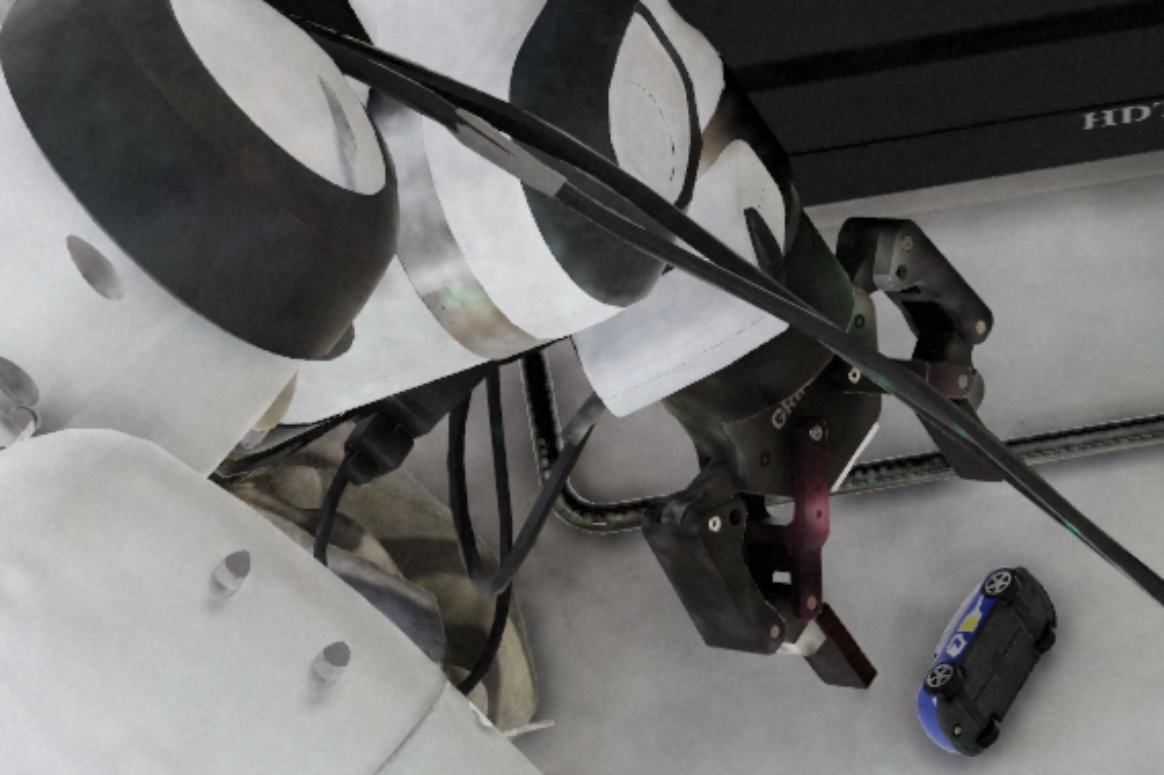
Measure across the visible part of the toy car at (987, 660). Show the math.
Actual size ≈ 3.4 cm
Endpoints: (942, 633), (1024, 682)
Size in the image = sqrt((1024 - 942)^2 + (682 - 633)^2) = 96 px
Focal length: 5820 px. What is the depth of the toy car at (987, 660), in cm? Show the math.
Depth = focal length * actual size / size in the image = 5820 * 3.4 / 96 = 206.1 cm
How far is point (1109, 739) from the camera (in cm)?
200.2
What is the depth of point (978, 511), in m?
2.052
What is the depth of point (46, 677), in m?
1.245
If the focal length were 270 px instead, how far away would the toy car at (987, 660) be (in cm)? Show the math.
Depth = focal length * actual size / size in the image = 270 * 3.4 / 96 = 9.6 cm
